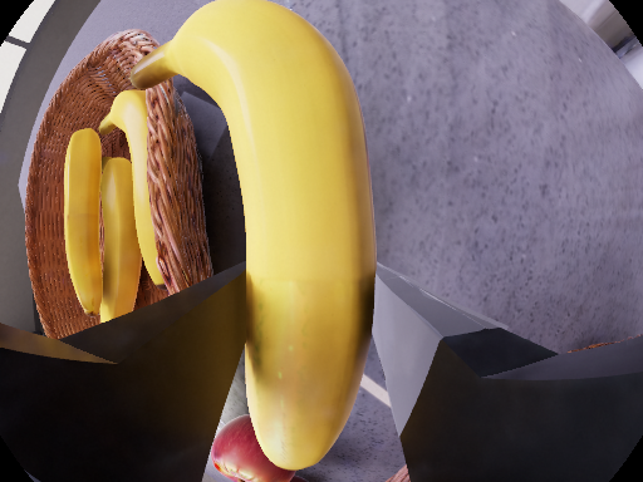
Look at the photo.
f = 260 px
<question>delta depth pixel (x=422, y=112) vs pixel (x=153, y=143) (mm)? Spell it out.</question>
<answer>Fifty millimetres</answer>
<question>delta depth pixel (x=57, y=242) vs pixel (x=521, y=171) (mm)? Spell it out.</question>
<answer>Fifty-eight millimetres</answer>
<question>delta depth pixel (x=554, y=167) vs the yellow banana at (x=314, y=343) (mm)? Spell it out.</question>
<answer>Eighty-one millimetres</answer>
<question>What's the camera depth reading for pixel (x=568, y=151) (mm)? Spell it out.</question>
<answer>One hundred thirty-five millimetres</answer>
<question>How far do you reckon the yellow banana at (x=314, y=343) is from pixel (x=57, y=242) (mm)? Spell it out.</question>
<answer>Three hundred sixty-four millimetres</answer>
